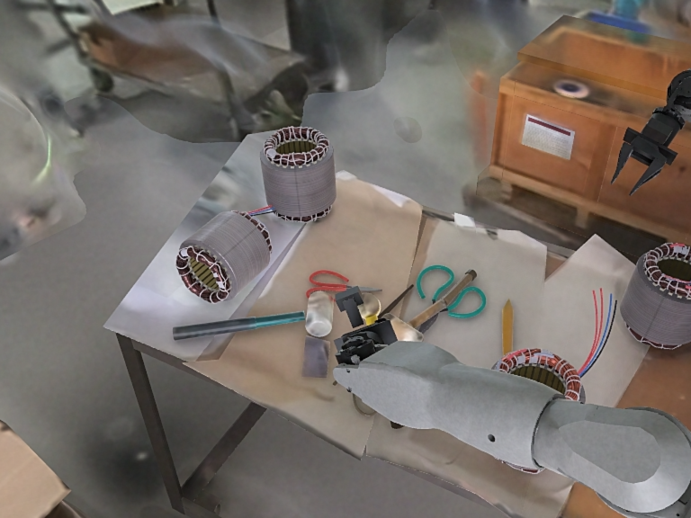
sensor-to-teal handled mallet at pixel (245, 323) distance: 1.31 metres
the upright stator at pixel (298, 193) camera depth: 1.51 metres
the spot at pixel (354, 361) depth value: 1.00 metres
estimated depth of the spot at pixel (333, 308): 1.37 metres
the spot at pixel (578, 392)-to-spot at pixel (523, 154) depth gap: 1.73 metres
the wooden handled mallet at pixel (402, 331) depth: 1.27 metres
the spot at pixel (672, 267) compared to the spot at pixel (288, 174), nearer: The spot at pixel (672, 267)
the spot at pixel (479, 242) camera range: 1.53 metres
